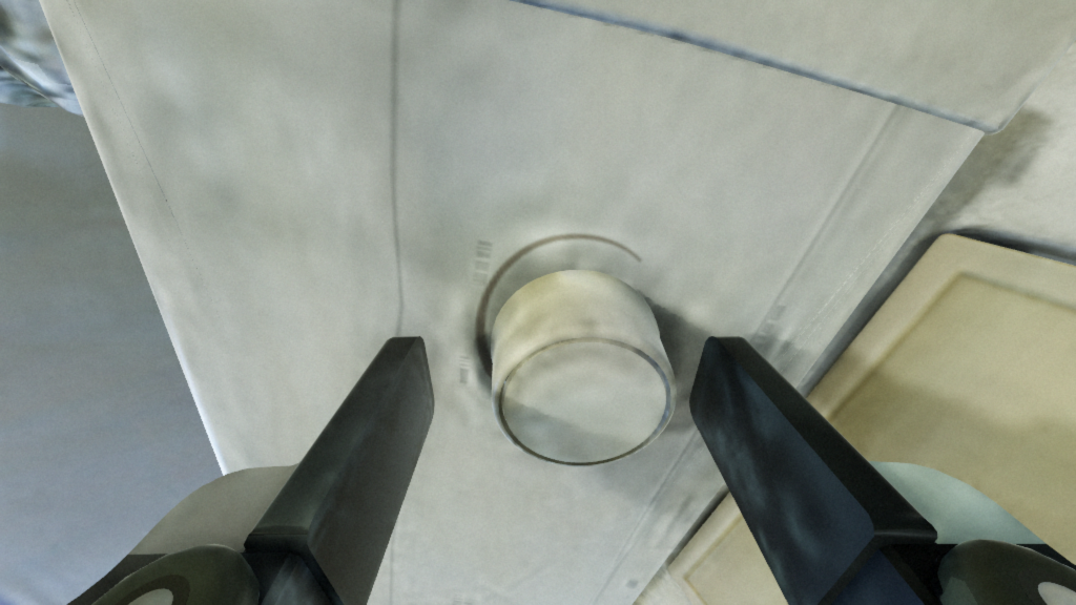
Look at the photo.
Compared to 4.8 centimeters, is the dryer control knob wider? No
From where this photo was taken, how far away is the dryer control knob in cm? 6 centimeters
